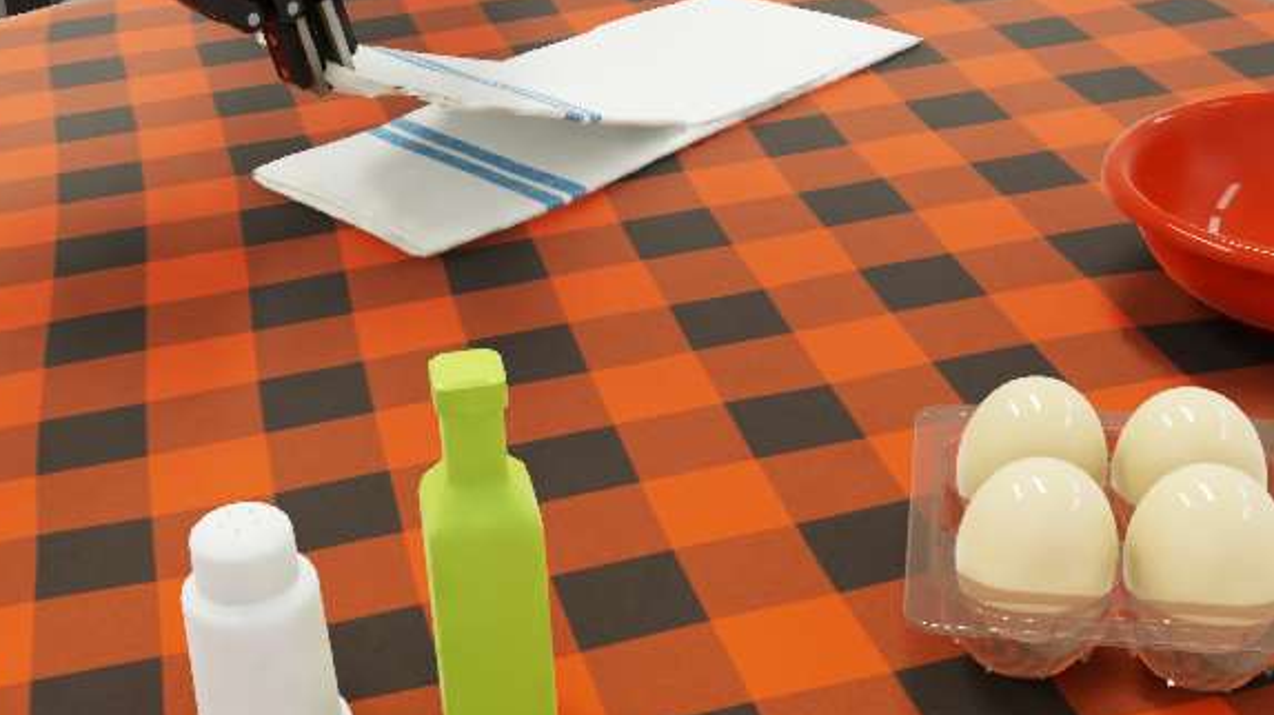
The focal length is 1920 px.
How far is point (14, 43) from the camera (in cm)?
110.1
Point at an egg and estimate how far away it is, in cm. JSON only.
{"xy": [1028, 518], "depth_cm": 51.2}
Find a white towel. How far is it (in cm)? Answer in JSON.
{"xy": [489, 127], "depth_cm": 91.8}
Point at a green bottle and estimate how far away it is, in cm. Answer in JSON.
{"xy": [489, 629], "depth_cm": 49.3}
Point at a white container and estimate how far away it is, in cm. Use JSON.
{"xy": [267, 682], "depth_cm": 50.4}
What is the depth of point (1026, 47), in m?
0.972
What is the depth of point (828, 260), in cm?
77.5
